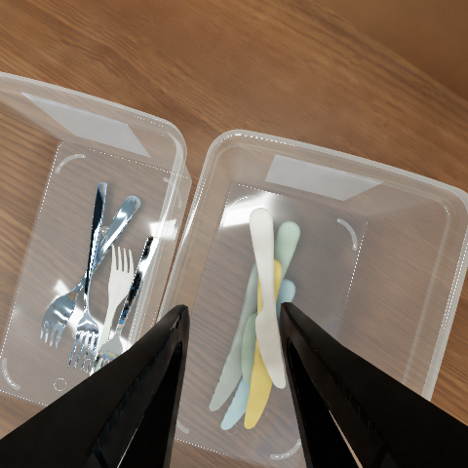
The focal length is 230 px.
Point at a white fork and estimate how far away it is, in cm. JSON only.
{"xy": [118, 290], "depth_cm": 24.7}
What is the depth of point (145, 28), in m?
0.25
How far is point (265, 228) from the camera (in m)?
0.21
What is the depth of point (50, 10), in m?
0.25
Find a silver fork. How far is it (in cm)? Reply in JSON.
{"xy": [58, 311], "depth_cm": 23.2}
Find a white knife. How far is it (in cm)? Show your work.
Pixel: (262, 240)
Edges: (258, 207), (272, 381)
Span in the image = √((272 - 258)² + (381 - 207)²) = 175 px
Physical span ≈ 16.5 cm
Distance = focal length · physical span / span in the image = 230 · 16.5 / 175 = 21.7 cm
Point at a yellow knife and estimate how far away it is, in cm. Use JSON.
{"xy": [261, 391], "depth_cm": 22.5}
